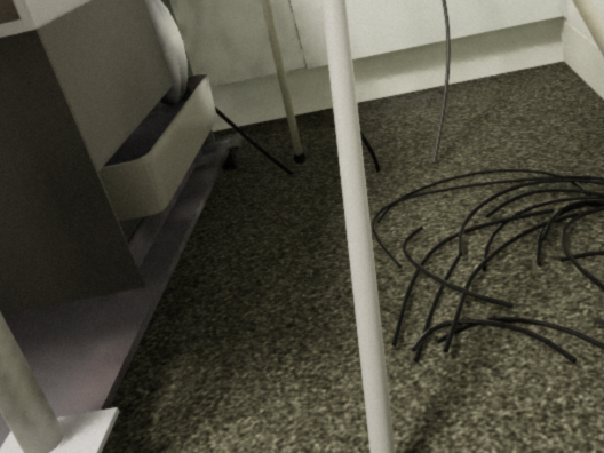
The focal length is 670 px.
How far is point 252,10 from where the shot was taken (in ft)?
4.890

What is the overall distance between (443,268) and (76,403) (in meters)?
0.492

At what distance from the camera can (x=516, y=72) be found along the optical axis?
5.082 ft

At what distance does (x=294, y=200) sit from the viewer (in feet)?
4.112

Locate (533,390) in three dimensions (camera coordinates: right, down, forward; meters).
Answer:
(0.248, 0.173, 0.725)

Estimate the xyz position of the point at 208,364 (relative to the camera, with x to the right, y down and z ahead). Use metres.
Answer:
(-0.117, 0.174, 0.910)

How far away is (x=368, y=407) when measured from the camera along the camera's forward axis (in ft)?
2.168

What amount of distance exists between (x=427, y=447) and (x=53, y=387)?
0.437 metres

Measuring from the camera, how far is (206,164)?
4.408 feet

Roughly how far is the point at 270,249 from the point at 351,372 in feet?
1.126

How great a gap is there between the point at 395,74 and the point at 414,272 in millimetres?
779

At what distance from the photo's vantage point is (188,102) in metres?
1.123

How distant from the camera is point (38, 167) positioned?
90.3cm

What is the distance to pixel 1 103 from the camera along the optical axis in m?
0.862

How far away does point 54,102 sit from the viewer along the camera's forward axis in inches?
33.65

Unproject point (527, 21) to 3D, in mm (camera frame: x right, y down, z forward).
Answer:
(513, -465, 1451)
